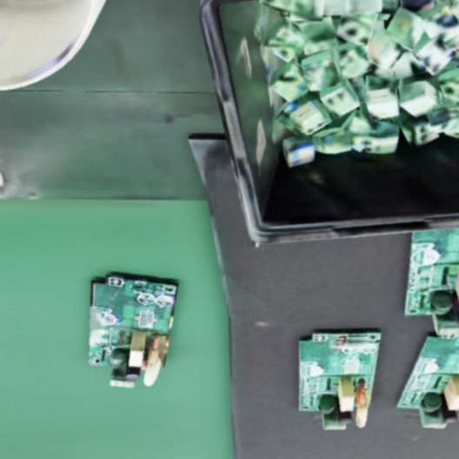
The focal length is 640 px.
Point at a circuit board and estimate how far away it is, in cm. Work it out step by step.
Pixel: (346, 367)
Edges: (299, 380), (373, 380)
Size in the image = 373 − 299 = 74 px
Physical size ≈ 4.6 cm
Depth = focal length × physical size ÷ size in the image = 640 × 4.6 ÷ 74 = 39.8 cm
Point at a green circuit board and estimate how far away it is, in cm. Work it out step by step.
Pixel: (123, 333)
Edges: (89, 327), (169, 337)
Size in the image = √((169 − 89)² + (337 − 327)²) = 81 px
Physical size ≈ 4.6 cm
Depth = focal length × physical size ÷ size in the image = 640 × 4.6 ÷ 81 = 36.3 cm
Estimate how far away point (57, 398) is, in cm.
42.6
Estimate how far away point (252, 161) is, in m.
0.217
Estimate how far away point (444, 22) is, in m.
0.218
